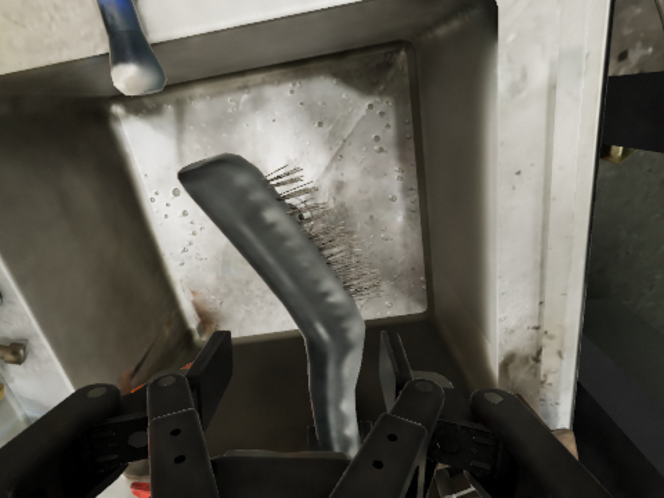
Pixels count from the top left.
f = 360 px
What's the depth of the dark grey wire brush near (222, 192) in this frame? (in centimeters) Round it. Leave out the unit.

13

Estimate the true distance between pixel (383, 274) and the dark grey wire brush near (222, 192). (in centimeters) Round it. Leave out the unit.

58

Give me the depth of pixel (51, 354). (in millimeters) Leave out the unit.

407

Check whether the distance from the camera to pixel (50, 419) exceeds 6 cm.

Yep.

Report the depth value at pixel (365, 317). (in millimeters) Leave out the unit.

711

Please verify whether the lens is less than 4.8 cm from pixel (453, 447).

Nope.

